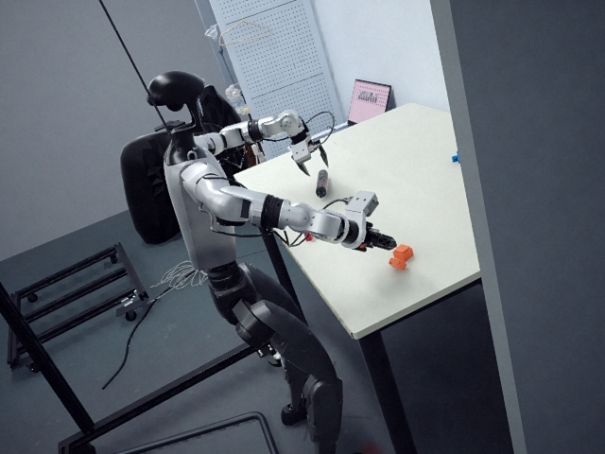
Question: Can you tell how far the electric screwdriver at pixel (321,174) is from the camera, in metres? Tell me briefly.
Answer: Estimated at 1.69 metres.

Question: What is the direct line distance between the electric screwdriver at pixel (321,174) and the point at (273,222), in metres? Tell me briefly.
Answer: ~0.71 metres

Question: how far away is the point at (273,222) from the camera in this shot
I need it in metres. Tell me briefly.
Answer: Roughly 1.01 metres from the viewpoint.

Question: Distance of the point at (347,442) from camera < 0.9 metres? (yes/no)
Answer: no

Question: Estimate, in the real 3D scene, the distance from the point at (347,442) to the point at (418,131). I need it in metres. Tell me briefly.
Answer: approx 1.08 metres

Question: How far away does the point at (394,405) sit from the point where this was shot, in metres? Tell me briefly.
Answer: 1.12 metres from the camera.

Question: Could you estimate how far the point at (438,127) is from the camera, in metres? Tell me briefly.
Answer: Roughly 1.84 metres from the viewpoint.

